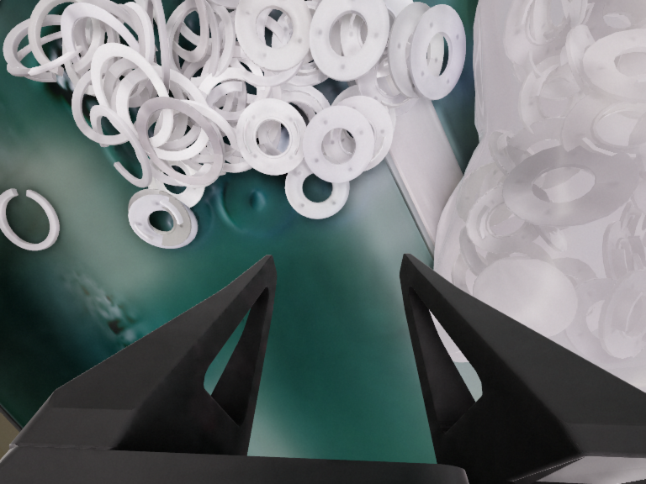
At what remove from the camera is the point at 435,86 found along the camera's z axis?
0.482 feet

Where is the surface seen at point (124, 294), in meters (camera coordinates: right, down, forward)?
(-0.174, 0.046, 0.208)

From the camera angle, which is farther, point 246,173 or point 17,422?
point 17,422

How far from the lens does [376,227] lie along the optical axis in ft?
0.599

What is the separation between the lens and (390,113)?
0.510ft

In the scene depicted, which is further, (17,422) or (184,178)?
(17,422)

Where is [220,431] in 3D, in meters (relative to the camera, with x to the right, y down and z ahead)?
(-0.028, 0.052, 0.065)

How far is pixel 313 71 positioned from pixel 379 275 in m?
0.150

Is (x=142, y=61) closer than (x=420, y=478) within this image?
No

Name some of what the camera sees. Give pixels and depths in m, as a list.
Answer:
- ring (187, 111): 0.131 m
- disc (336, 202): 0.172 m

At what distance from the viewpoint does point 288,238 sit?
18.9cm

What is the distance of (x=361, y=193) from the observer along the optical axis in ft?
0.583

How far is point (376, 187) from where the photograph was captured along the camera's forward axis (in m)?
0.176

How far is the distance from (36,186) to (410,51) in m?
0.293

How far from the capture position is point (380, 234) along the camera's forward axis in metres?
0.184

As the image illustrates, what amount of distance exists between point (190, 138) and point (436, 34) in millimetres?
167

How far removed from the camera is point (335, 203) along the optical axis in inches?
6.81

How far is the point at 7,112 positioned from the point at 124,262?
0.451ft
